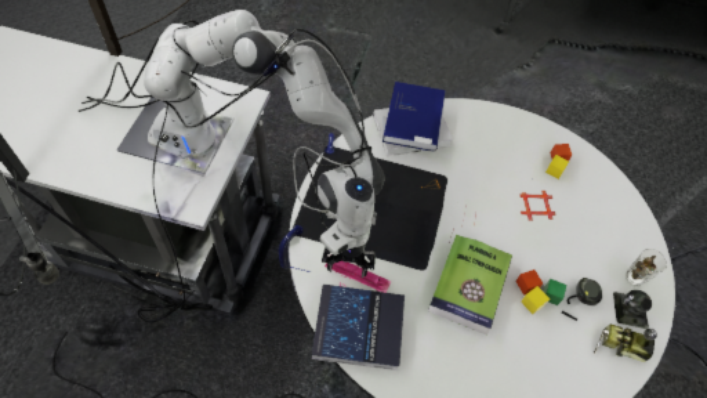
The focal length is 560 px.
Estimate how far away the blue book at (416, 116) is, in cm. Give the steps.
Actual size ≈ 18.7 cm
Opposite edges: (388, 111), (441, 121)
Size in pixels = √((441 - 388)² + (121 - 111)²) = 54 px
Distance = focal length · actual size / size in pixels = 560 · 18.7 / 54 = 193.9 cm
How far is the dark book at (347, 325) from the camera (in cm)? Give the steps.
Actual size ≈ 23.6 cm
Opposite edges: (316, 321), (401, 333)
Size in pixels = √((401 - 316)² + (333 - 321)²) = 86 px
Distance = focal length · actual size / size in pixels = 560 · 23.6 / 86 = 153.7 cm
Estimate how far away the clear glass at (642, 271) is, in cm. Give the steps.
Actual size ≈ 12.5 cm
Opposite edges: (631, 283), (661, 253)
Size in pixels = √((661 - 631)² + (283 - 253)²) = 42 px
Distance = focal length · actual size / size in pixels = 560 · 12.5 / 42 = 166.7 cm
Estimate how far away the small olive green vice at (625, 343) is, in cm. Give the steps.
Actual size ≈ 7.9 cm
Opposite edges: (623, 356), (628, 328)
Size in pixels = √((628 - 623)² + (356 - 328)²) = 28 px
Distance = focal length · actual size / size in pixels = 560 · 7.9 / 28 = 158.0 cm
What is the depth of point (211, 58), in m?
1.503
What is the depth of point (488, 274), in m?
1.648
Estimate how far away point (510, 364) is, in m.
1.552
